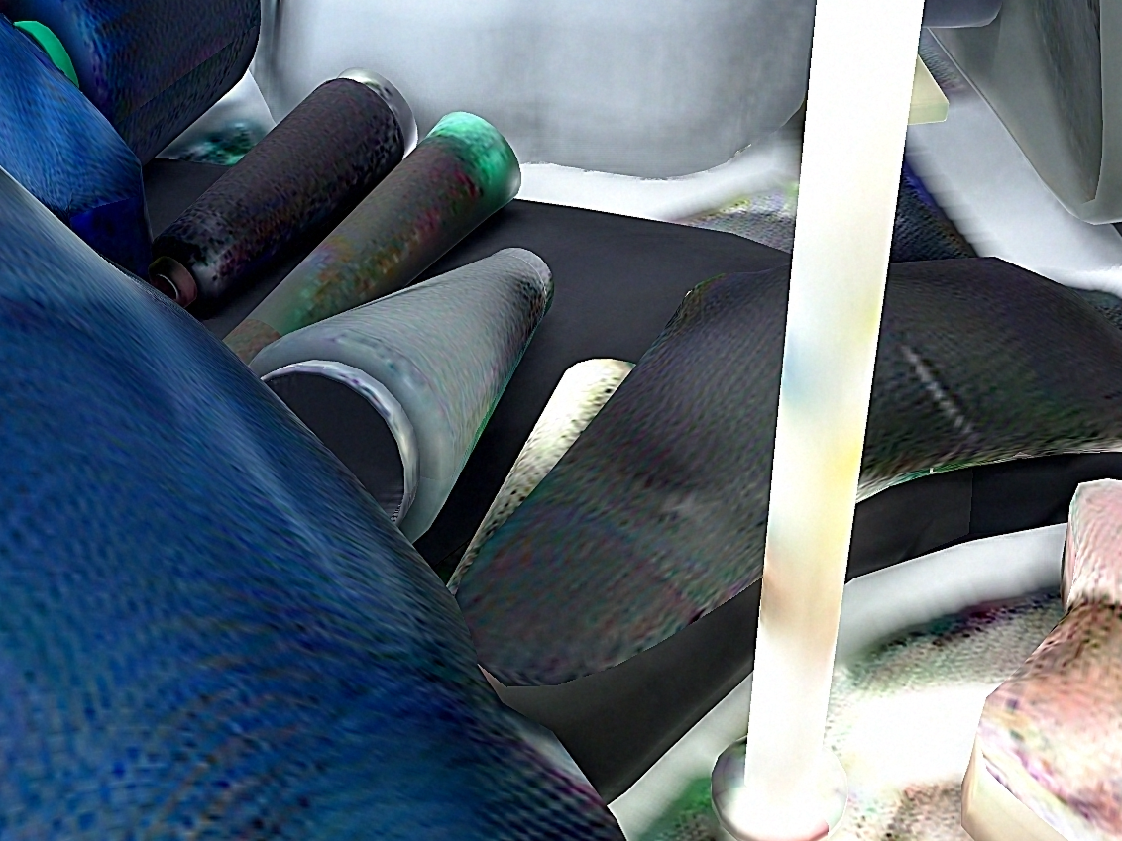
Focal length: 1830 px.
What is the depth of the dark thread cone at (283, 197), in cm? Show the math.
Physical size ~ 3.0 cm
Endpoints: (244, 155), (315, 231)
Size in pixels = sqrt((315 - 244)**2 + (231 - 155)**2) = 104 px
Depth = focal length * physical size / size in pixels = 1830 * 3.0 / 104 = 52.8 cm
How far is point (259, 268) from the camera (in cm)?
52.8
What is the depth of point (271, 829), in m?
0.322
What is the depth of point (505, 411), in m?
0.494
